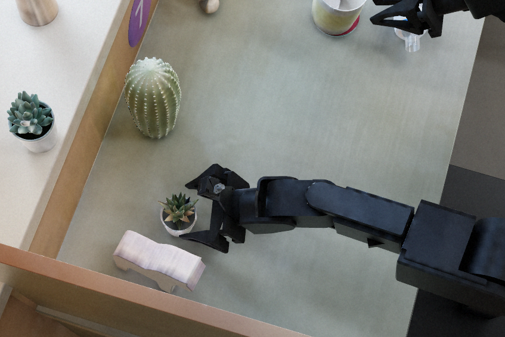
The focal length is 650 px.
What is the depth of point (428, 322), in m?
1.59
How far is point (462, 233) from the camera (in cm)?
86.6
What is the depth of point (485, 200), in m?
1.68
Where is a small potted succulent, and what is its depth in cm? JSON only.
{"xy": [174, 218], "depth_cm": 103.6}
